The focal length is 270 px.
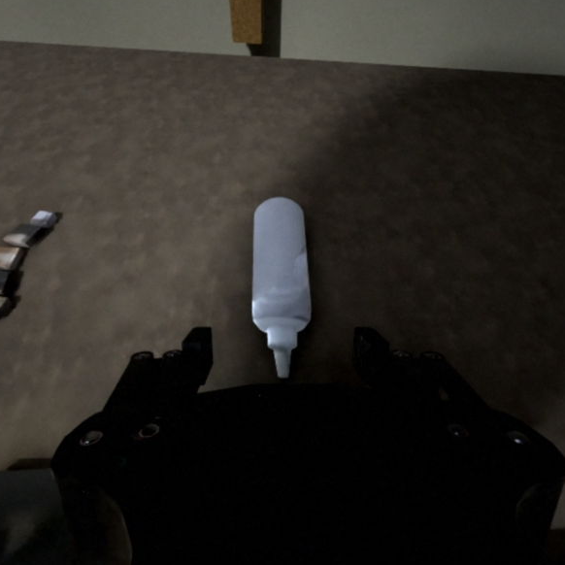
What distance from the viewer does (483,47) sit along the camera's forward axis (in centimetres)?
42.9

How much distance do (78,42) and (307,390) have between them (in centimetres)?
64.3

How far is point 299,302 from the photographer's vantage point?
0.168 metres

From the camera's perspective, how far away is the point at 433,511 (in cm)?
3.7

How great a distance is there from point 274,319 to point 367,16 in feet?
1.527

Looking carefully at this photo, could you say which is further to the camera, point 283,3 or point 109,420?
point 283,3

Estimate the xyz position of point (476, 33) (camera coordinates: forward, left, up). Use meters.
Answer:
(0.416, -0.261, 0.336)

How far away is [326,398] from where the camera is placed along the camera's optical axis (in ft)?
0.202

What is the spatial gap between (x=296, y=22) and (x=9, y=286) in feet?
1.579

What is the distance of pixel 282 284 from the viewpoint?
0.170 metres

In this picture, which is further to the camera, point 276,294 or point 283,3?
point 283,3

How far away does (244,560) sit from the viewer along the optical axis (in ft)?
0.096

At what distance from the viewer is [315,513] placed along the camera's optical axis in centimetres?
3.5

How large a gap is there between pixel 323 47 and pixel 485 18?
0.691ft

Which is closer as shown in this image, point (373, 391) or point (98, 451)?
point (98, 451)

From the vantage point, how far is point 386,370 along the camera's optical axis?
0.293ft

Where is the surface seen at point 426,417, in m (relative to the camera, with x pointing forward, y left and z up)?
(0.056, -0.029, -0.029)
